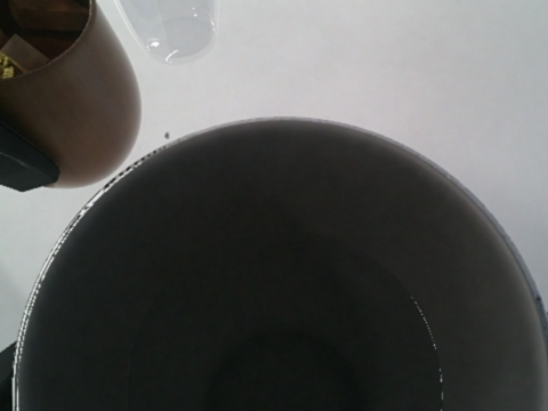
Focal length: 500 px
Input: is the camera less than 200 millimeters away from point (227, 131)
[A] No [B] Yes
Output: B
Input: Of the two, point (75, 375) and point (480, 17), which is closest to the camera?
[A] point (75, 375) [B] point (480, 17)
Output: A
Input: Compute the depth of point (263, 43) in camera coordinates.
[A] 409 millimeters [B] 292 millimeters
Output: A
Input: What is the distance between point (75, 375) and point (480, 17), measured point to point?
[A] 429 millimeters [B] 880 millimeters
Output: A
